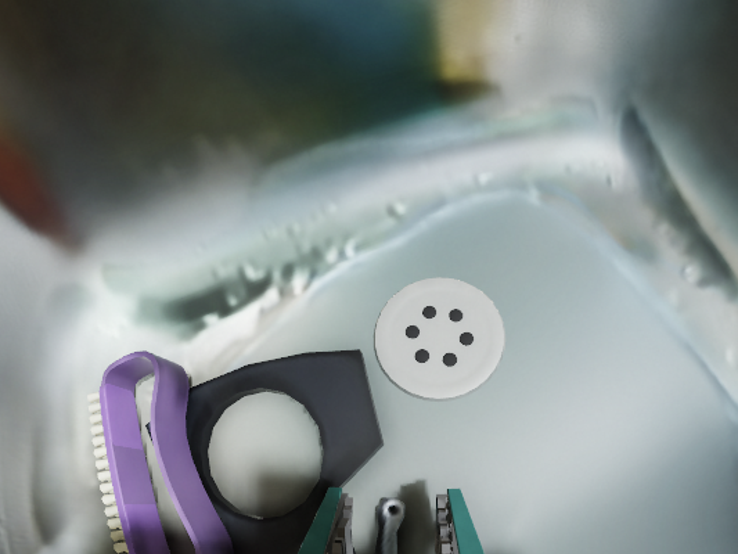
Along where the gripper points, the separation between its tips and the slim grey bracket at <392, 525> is 0.015 meters.
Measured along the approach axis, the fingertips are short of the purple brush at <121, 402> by 0.036 meters.
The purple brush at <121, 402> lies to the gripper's left.
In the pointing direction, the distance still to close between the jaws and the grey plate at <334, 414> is 0.036 meters.
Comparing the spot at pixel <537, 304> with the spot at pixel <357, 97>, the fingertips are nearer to the spot at pixel <537, 304>.
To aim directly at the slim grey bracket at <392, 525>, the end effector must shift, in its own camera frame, down.
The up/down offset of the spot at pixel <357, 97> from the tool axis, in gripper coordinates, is 0.157 meters up.
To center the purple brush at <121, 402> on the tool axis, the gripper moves 0.123 meters to the left and 0.017 meters up.
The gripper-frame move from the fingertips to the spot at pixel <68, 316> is 0.171 meters to the left, 0.051 meters up and 0.052 meters forward.
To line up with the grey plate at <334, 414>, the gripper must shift left.
